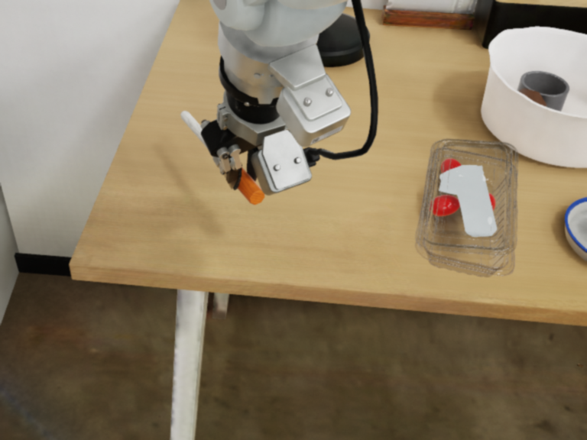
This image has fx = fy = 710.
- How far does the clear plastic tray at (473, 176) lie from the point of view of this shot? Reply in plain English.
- Looks like 818mm.
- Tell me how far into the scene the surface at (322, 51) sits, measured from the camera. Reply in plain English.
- Roughly 1050mm.
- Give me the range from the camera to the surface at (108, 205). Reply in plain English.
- I'd say 798mm.
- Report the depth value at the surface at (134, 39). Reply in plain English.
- Close to 1284mm.
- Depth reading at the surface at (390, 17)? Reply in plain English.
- Estimated at 1171mm.
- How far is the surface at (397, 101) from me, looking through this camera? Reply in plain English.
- The depth is 1006mm.
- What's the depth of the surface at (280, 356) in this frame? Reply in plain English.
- Somewhere near 1567mm.
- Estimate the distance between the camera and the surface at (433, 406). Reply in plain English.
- Roughly 1498mm.
